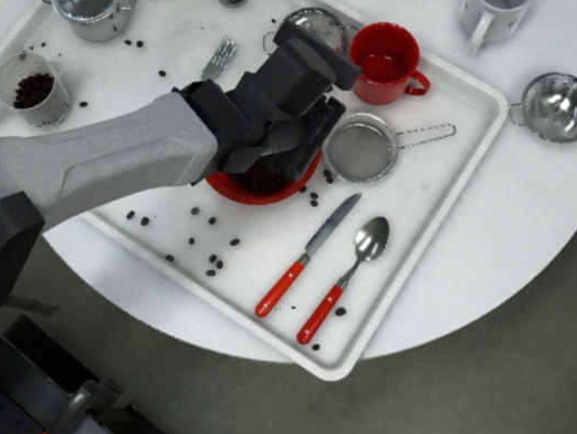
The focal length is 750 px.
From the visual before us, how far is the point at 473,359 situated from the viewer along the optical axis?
1.661 meters

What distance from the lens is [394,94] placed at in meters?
1.000

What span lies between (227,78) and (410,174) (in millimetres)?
288

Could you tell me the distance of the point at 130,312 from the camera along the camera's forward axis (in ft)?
3.197

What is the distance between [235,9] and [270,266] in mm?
379

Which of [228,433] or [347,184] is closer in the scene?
[347,184]

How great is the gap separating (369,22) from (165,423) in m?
1.008

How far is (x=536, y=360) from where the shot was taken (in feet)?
5.445

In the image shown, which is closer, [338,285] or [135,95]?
[338,285]

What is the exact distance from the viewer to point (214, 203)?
100.3 cm

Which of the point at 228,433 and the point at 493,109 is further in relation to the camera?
the point at 228,433

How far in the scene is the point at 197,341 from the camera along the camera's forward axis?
964 millimetres

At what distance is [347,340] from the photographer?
0.956m

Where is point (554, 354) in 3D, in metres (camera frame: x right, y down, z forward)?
(0.582, 0.301, 1.662)

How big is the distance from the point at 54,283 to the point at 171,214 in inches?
32.37

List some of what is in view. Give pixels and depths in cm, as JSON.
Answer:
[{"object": "steel colander", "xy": [568, 116], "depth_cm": 102.1}, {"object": "light grey mug", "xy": [480, 19], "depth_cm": 100.3}, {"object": "red mug", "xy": [398, 48], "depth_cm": 101.4}, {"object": "clear measuring cup", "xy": [10, 92], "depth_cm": 100.6}]

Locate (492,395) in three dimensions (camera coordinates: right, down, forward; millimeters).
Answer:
(441, 386, 1642)

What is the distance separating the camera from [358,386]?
1.649 meters
